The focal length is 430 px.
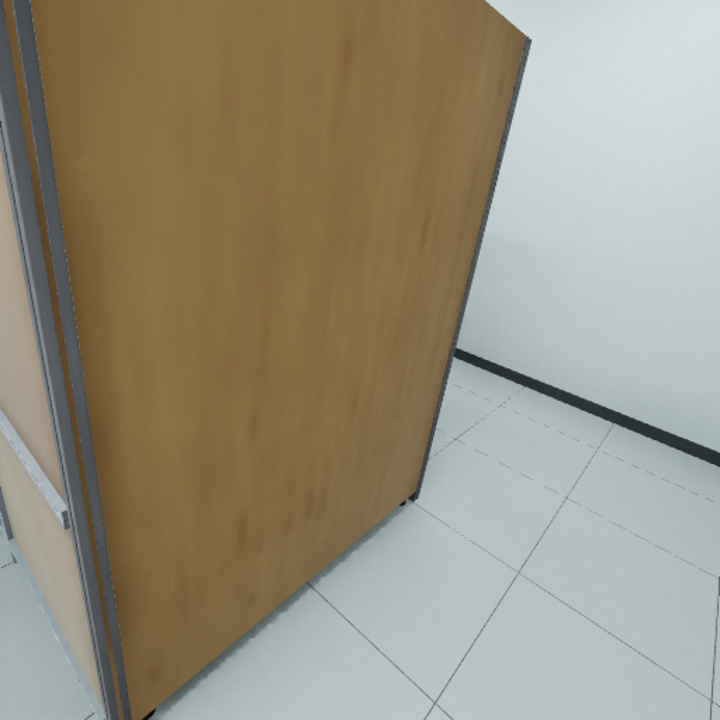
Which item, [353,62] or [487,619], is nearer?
[353,62]

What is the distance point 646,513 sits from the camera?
2023 millimetres

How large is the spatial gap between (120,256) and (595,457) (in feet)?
8.308

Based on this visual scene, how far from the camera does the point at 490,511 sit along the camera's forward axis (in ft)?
6.218

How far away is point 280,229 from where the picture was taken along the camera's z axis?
0.794 m

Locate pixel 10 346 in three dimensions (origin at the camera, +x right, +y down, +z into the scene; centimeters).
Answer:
(-58.0, -2.2, 71.8)

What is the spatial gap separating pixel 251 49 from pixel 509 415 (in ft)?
8.140

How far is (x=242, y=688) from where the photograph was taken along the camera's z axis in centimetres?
114.6

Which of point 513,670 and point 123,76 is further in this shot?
point 513,670

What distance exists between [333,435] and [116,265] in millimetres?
732

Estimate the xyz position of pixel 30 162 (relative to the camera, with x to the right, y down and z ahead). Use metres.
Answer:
(-0.374, -0.224, 0.490)

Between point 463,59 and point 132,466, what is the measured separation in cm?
112.6

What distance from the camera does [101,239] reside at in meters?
0.575

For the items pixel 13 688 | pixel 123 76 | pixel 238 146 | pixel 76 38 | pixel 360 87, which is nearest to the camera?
pixel 76 38

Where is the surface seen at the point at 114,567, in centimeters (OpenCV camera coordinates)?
(-44.7, 37.8, 78.8)

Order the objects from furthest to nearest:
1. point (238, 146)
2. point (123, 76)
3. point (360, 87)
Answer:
point (360, 87) → point (238, 146) → point (123, 76)

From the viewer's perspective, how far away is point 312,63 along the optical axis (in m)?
0.719

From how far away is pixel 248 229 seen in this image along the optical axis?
2.433 feet

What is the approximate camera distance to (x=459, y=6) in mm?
941

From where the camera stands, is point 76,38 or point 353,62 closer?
point 76,38

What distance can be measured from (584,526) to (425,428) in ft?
2.905

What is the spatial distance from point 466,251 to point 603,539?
138.1 cm

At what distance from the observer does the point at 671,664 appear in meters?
1.370
